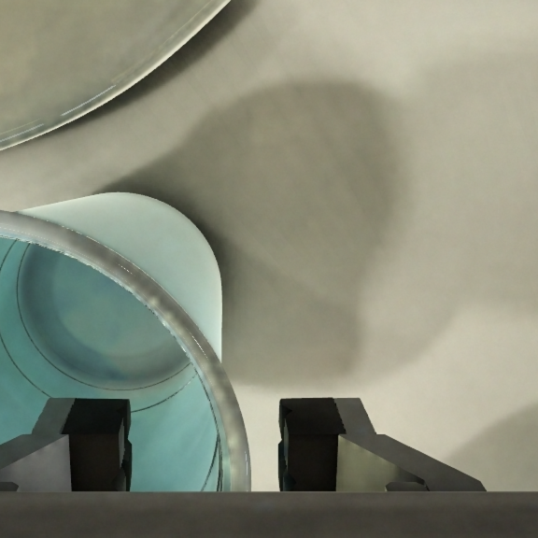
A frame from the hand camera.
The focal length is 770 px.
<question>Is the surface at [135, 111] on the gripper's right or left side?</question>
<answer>left</answer>
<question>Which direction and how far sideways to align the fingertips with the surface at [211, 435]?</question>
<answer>1 mm to the right</answer>
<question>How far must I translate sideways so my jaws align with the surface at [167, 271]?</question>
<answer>8 mm to the left</answer>
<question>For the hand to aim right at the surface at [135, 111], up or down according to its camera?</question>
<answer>up</answer>
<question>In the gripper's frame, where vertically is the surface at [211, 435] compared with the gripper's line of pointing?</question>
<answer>11 mm down</answer>
